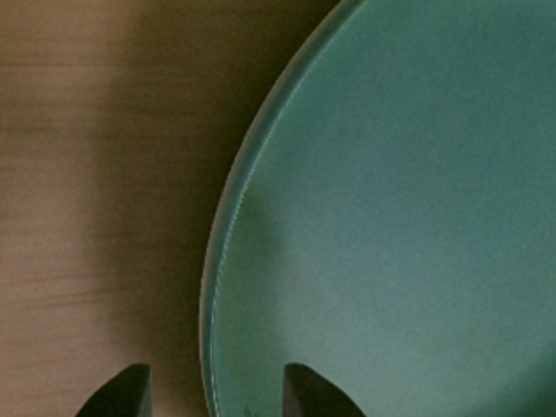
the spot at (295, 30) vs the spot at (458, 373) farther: The spot at (458, 373).
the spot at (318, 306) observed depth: 23.4 cm.
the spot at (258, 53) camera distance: 20.5 cm.
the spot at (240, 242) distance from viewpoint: 20.8 cm.
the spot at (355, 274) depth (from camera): 23.8 cm.
